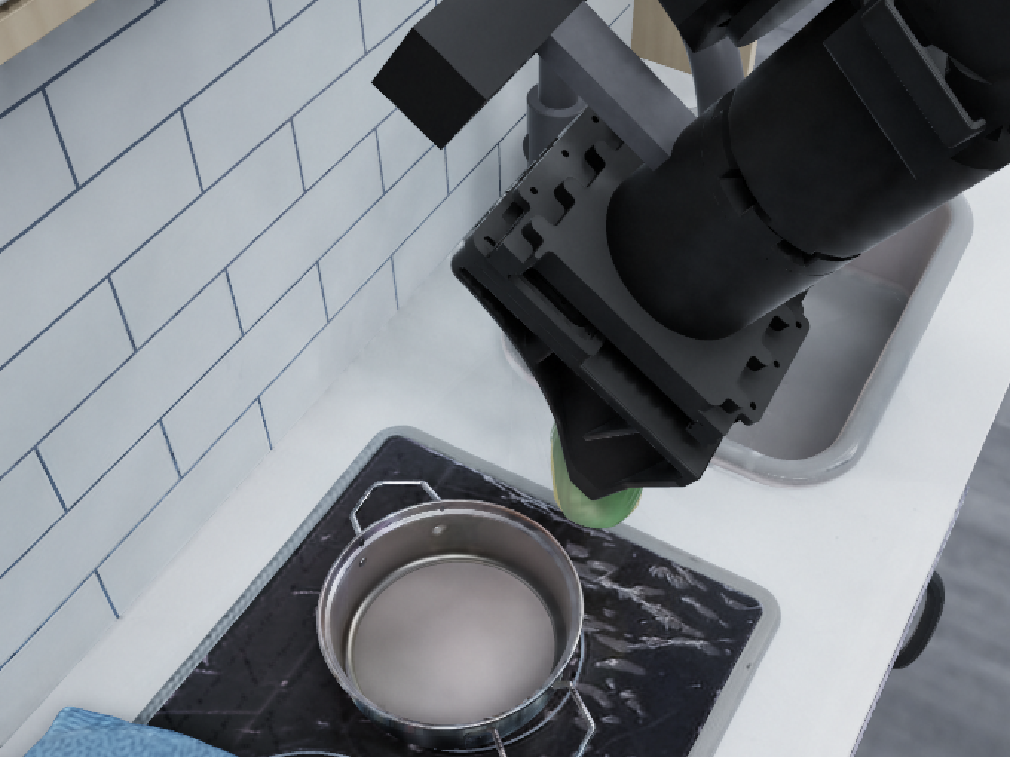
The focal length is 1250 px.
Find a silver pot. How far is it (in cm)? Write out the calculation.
Location: (434, 588)
Edge pixels: (323, 582), (570, 660)
Span in the image = sqrt((570 - 323)^2 + (660 - 582)^2) = 259 px
Actual span ≈ 9.9 cm
Depth = focal length * actual span / span in the image = 1250 * 9.9 / 259 = 47.8 cm
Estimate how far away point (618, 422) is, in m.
0.400
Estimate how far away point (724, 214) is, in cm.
32.5
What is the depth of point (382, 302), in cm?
59.8
